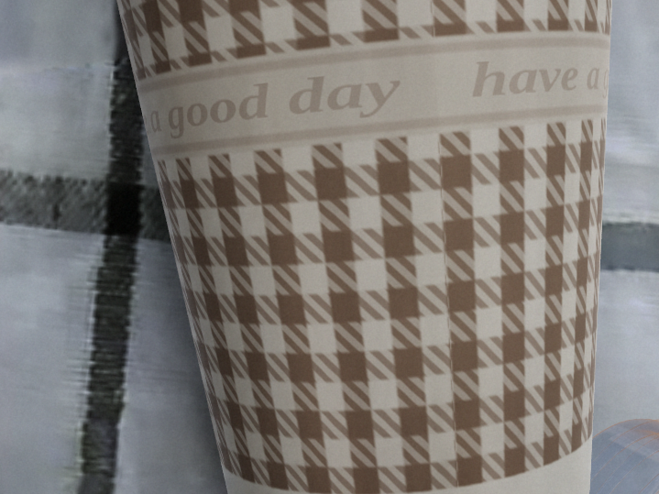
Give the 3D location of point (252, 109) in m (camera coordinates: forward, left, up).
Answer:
(0.115, 0.008, 0.015)

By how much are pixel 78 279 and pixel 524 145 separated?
79 mm

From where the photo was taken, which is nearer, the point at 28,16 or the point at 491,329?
the point at 491,329

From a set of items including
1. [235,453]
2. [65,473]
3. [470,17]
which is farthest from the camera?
[65,473]

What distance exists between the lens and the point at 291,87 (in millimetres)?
113

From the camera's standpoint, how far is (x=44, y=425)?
163mm

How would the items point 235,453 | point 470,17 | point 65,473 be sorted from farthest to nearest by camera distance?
point 65,473, point 235,453, point 470,17

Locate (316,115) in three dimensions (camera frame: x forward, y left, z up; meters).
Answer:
(0.113, 0.001, 0.014)

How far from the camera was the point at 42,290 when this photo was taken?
0.164 metres

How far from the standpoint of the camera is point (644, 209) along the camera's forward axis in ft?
0.596

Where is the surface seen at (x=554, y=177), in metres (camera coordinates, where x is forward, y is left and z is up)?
(0.120, -0.026, 0.008)

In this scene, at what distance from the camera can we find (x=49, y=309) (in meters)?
0.164

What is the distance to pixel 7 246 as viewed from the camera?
16.3cm

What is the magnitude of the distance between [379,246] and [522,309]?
1.9 centimetres

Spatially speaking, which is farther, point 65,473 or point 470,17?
point 65,473

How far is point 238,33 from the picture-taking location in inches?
4.49

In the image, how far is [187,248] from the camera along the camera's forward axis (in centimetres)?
12.9

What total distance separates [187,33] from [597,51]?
0.048 meters

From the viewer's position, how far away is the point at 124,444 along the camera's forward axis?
0.540 ft

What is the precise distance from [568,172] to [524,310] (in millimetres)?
17

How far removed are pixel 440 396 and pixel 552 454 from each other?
0.018 m

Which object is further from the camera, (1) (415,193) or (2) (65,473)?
(2) (65,473)

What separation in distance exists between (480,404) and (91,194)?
76mm
